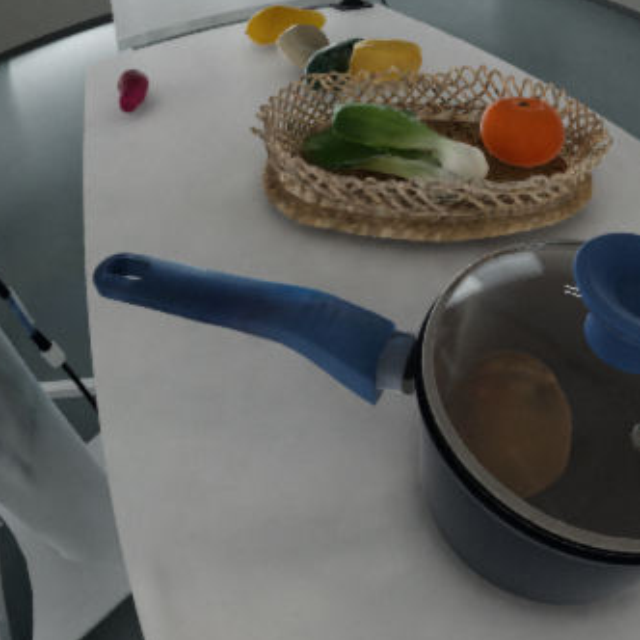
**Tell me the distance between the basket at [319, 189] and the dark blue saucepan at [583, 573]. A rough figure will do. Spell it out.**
thirty-two centimetres

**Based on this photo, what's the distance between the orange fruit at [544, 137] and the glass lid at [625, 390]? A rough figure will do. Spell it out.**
thirty-two centimetres

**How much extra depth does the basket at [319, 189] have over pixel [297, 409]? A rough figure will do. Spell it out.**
nine centimetres

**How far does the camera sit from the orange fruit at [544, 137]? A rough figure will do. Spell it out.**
forty-two centimetres

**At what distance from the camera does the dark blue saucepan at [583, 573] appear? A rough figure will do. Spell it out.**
seventeen centimetres

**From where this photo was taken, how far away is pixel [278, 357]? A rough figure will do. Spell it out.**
thirty-four centimetres

